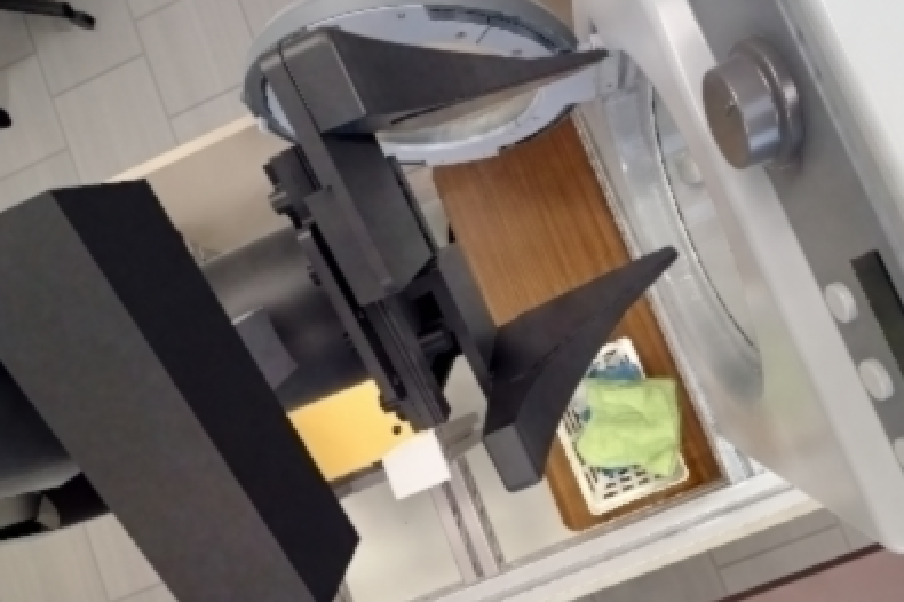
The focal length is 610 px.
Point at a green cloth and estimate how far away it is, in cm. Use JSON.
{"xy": [628, 426], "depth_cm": 57.4}
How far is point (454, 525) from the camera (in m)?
0.620
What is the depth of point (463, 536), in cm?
62.9
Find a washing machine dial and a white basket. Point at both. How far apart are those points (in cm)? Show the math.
Washing machine dial: at (749, 104), depth ≈ 20.6 cm
White basket: at (623, 497), depth ≈ 58.0 cm
Gap in the image plane ≈ 23.8 cm
Depth gap = 58.0 - 20.6 = 37.4 cm
Straight-line distance = √(gap in the image plane² + depth gap²) = √(23.8² + 37.4²) = 44.3 cm
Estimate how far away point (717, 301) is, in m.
0.528
